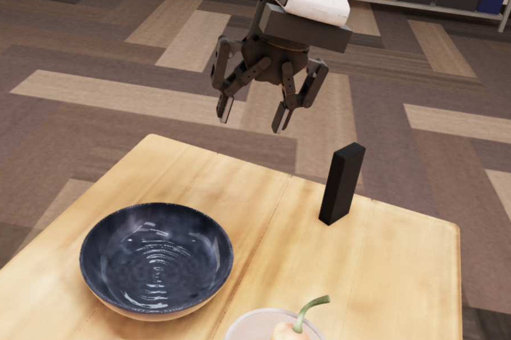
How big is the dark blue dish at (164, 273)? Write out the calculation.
Physical span ≈ 19.8 cm
Edges: (79, 261), (233, 261)
Span in pixels = 233 - 79 = 154 px
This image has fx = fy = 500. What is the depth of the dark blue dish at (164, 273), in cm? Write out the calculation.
Depth = focal length · physical span / span in pixels = 500 · 19.8 / 154 = 64.3 cm
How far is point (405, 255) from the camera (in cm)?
78.9
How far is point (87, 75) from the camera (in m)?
2.383
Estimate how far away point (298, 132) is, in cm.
211.7
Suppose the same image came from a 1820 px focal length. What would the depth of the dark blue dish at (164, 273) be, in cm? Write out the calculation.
Depth = focal length · physical span / span in pixels = 1820 · 19.8 / 154 = 234.0 cm
